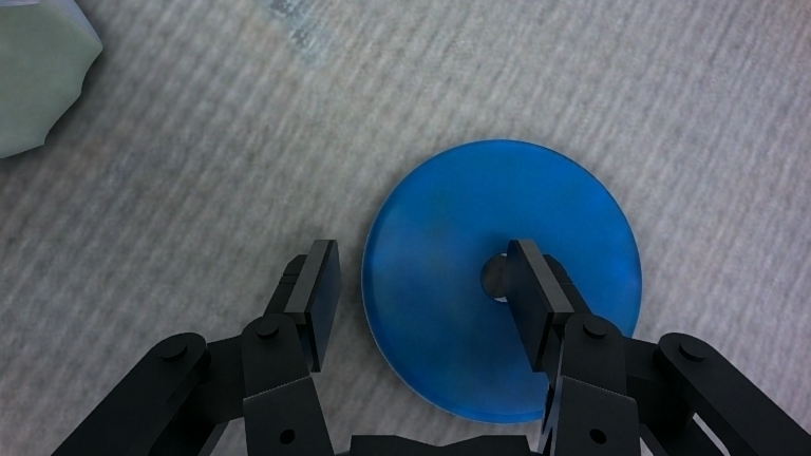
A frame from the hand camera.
Camera view: the surface at <774, 193> left or right of the gripper?
right

Does the surface at <21, 211> appear on the left or right relative to the tool tip?
left

Could you work out how far sideways the hand needs to shift to line up with the surface at <505, 242> (millimetres)?
30 mm right

What is the remaining forward travel for the fingers to reach the surface at <21, 211> (millimetres)?
roughly 26 mm

